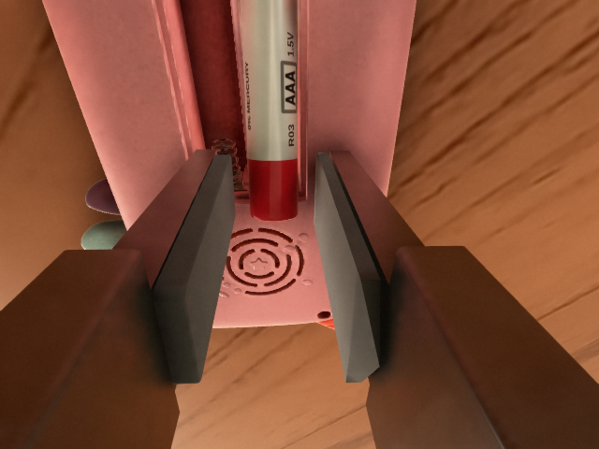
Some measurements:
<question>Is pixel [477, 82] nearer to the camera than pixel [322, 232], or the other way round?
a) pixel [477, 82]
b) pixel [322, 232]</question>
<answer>b</answer>
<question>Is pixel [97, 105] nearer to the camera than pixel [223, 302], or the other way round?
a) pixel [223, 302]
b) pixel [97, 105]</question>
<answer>b</answer>
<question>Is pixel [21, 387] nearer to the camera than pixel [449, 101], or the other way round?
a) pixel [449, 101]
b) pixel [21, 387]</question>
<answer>b</answer>
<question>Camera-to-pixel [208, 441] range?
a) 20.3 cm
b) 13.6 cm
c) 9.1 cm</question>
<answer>a</answer>
